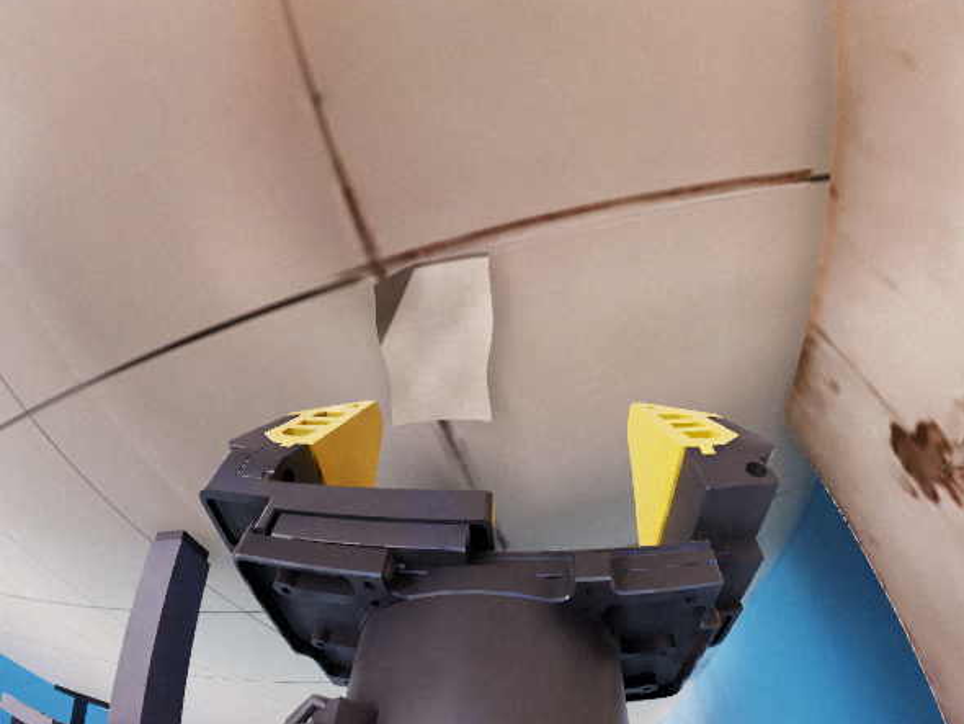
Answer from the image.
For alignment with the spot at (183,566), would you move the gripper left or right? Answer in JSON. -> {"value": "left"}
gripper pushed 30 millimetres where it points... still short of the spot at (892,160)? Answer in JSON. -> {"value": false}
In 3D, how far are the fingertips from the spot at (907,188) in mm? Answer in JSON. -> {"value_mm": 200}
